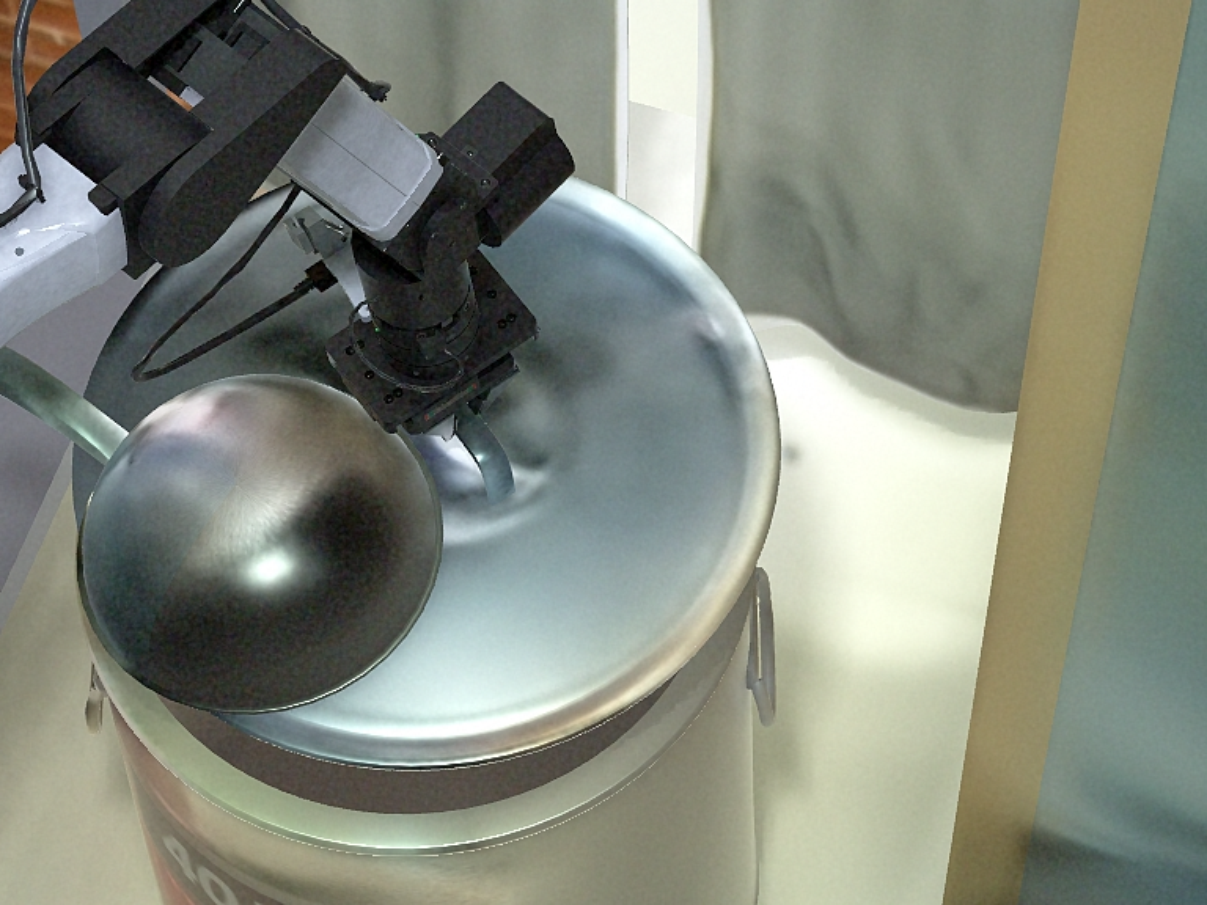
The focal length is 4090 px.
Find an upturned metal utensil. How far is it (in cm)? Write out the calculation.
Pixel: (228, 599)
Endpoints: (194, 708), (228, 377)
Span in the image = √((228 − 194)² + (708 − 377)²) = 333 px
Actual span ≈ 18.6 cm
Distance from the camera = focal length × actual span ÷ span in the image = 4090 × 18.6 ÷ 333 = 228.5 cm
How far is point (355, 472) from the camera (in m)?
2.250
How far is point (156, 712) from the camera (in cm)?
235.6
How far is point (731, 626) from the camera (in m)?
2.376
